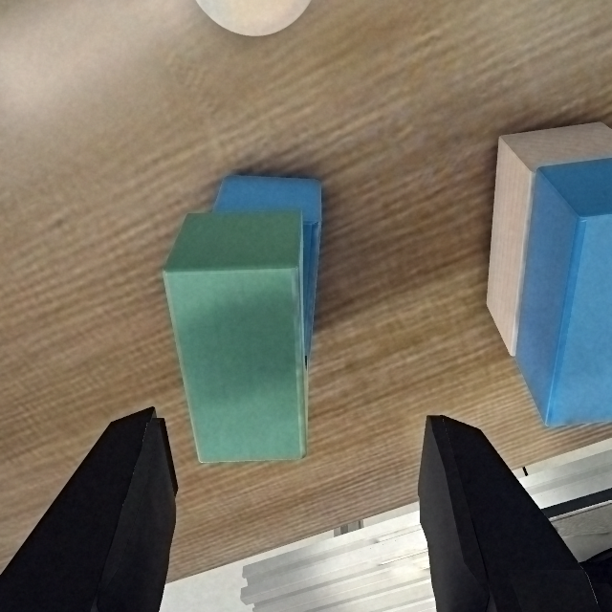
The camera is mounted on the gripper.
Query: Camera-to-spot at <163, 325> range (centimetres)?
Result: About 20.9 cm.
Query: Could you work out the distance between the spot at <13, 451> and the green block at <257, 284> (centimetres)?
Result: About 17.3 cm.
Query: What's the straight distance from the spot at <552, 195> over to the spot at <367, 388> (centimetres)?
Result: About 11.3 cm.
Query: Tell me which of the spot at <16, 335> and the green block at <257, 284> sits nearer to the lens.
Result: The green block at <257, 284>.
